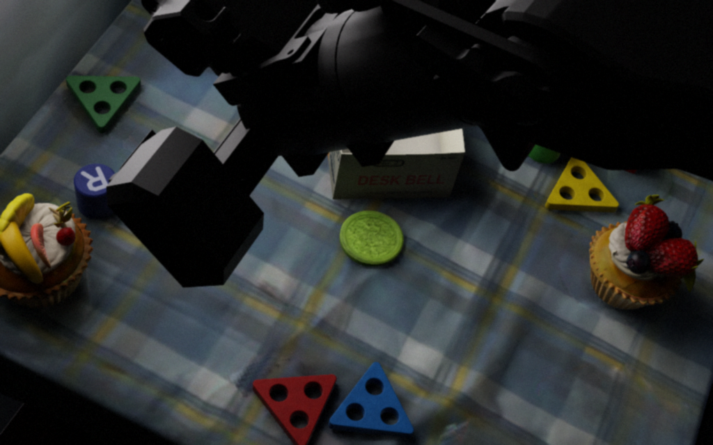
### Estimate the distance between the camera and the red triangle at column 306, row 407. Use inches.
28.6in

### between the blue triangle at column 370, row 405 and the green triangle at column 103, row 88 which is further from camera
the green triangle

### Taking depth into account, what's the distance between the green triangle at column 103, row 88 and the red triangle at column 306, row 407, in inches?
11.4in

### How far does the camera sit from the yellow triangle at column 578, row 191, in inches?
33.3in

